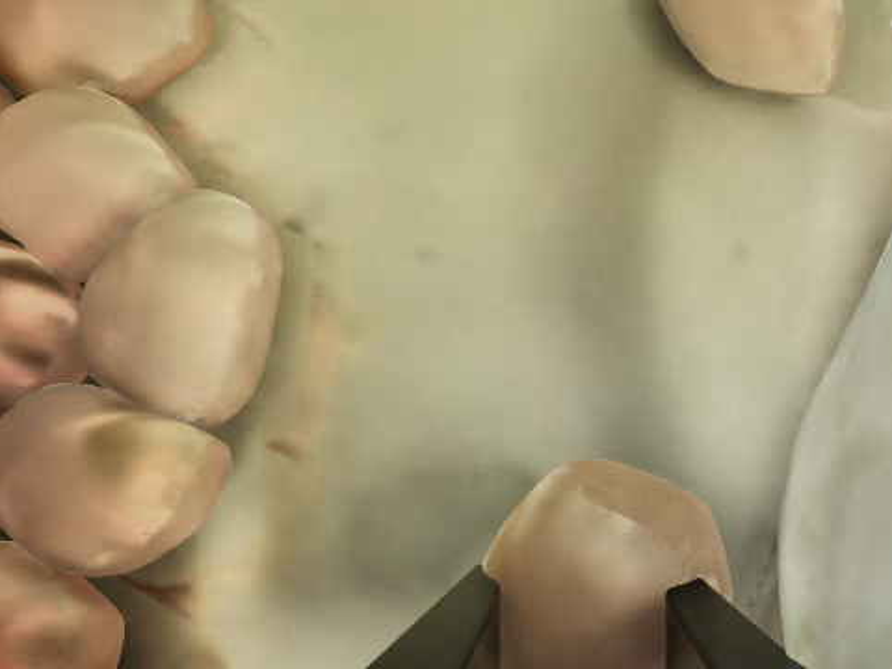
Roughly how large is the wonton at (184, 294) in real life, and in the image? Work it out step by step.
Real span ≈ 3.8 cm
Opposite edges: (146, 409), (219, 191)
Apparent span = √((219 - 146)² + (409 - 191)²) = 230 px
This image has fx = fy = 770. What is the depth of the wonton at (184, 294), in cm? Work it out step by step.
Depth = focal length · real span / apparent span = 770 · 3.8 / 230 = 12.7 cm
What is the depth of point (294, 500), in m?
0.137
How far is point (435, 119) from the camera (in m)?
0.160
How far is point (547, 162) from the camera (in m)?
0.161
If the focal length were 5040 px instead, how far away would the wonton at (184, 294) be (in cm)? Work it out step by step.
Depth = focal length · real span / apparent span = 5040 · 3.8 / 230 = 83.3 cm
